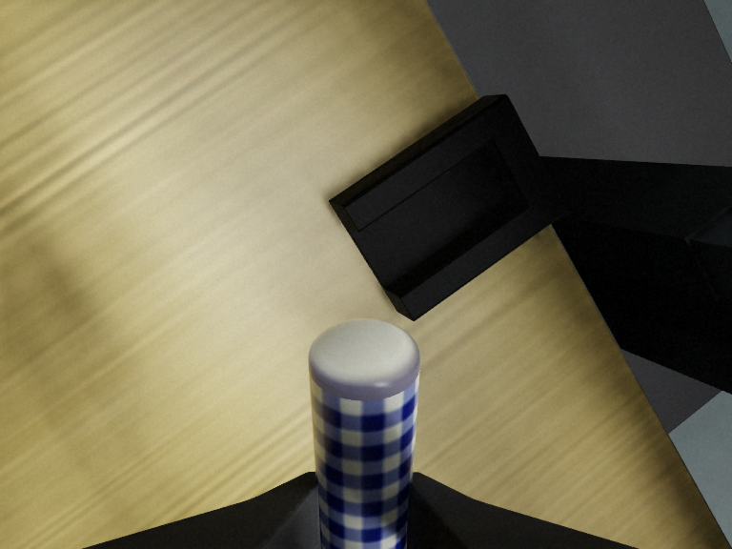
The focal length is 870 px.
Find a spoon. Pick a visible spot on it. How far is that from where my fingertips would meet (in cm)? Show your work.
Where the fingertips would meet: at (363, 509), depth ≈ 14.7 cm
Spoon: at (365, 355), depth ≈ 11.5 cm
Ahead = object depth - fingertip depth = 11.5 - 14.7 = -3.2 cm
Right of the fingertips ≈ 0.0 cm
Down from the fingertips ≈ -2.9 cm
Distance = √(ahead² + right² + down²) = √((-3.2)² + 0.0² + (-2.9)²) = 4.3 cm
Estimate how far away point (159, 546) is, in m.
0.081
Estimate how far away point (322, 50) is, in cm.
32.5
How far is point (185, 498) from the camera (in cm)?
33.7
